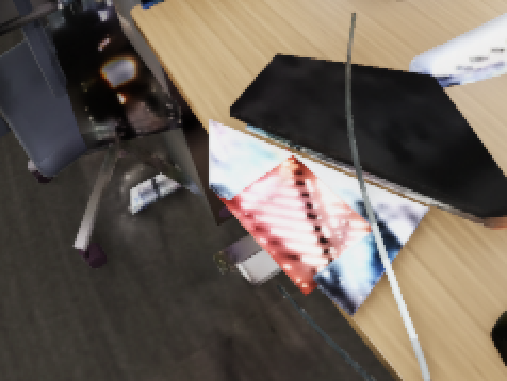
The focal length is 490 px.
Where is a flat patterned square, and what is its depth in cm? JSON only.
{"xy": [309, 209], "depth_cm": 50.6}
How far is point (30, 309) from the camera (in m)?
1.157
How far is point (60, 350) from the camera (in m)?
1.089
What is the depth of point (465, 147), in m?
0.527
